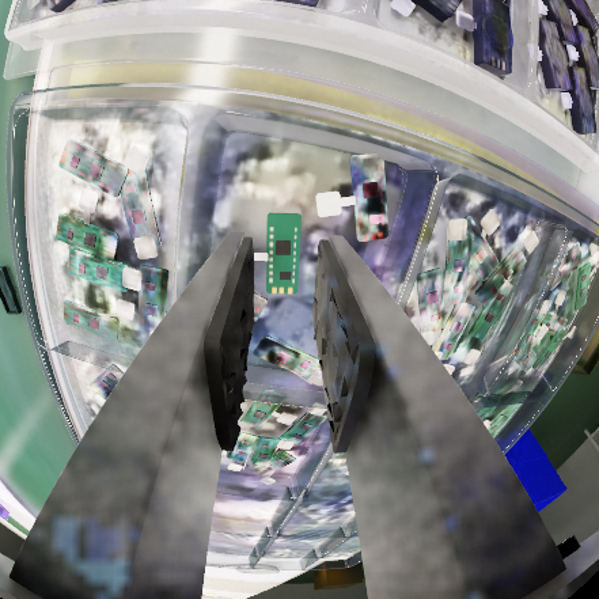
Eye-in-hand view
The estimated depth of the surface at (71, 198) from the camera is 3.3 in.
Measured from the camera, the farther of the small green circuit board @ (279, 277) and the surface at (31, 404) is the surface at (31, 404).
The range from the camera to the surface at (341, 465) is 6.6 in.
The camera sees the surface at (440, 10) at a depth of 2.4 in.
